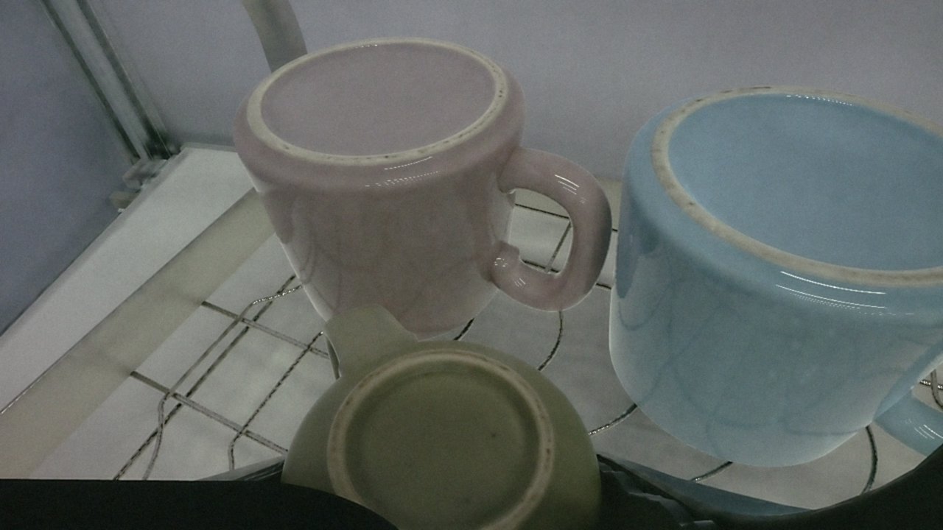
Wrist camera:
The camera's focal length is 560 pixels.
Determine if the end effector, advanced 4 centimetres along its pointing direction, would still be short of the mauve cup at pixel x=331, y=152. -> Yes
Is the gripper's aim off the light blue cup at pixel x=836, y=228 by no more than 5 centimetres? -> No
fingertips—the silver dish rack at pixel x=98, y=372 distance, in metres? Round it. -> 0.16 metres
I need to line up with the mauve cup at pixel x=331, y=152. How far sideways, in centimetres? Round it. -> Left 4 centimetres
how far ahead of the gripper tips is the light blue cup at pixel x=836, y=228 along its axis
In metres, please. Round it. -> 0.03 metres
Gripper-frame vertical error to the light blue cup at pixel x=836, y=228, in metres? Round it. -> Up 0.04 metres
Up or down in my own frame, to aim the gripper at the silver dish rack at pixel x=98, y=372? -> Down
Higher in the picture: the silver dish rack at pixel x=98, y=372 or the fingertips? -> The silver dish rack at pixel x=98, y=372
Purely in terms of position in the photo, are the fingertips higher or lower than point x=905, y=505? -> Higher
